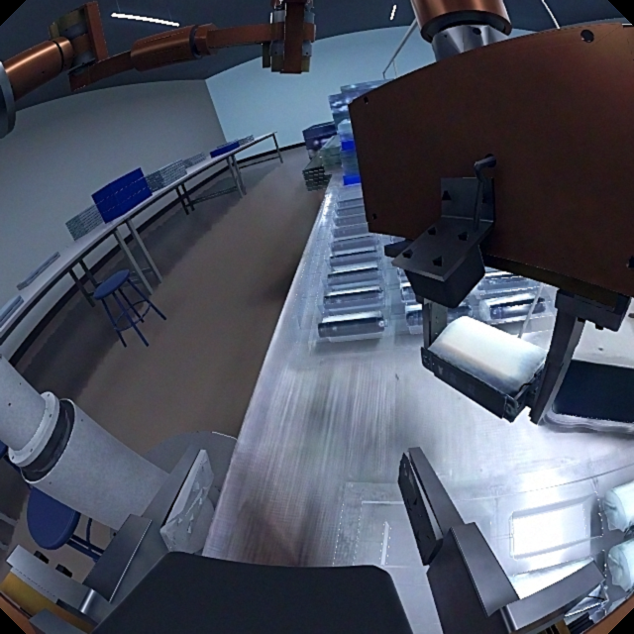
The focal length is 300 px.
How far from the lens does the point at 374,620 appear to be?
13mm

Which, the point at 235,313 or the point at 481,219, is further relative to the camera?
the point at 235,313

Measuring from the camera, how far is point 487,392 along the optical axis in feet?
0.423

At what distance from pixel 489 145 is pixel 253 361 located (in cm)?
144.1

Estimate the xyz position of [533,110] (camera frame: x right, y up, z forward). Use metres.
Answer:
(0.069, 0.066, 0.060)

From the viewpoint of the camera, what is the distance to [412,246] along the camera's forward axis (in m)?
0.112

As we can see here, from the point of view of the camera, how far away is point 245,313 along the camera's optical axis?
1776 mm

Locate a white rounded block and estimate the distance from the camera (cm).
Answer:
(479,362), 14.5 cm

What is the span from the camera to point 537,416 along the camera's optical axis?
0.111 metres

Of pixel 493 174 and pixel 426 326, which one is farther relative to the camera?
pixel 426 326

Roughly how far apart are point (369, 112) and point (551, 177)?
10.3 centimetres

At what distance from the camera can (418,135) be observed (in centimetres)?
11.0

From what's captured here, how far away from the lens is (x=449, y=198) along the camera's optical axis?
0.107 m

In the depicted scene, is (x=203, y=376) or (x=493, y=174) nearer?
(x=493, y=174)

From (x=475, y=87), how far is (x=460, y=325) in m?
0.136

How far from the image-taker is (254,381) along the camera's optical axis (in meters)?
1.336

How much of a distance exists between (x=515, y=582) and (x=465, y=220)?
221mm

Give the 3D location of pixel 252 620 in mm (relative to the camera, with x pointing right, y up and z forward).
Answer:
(-5, -22, 13)
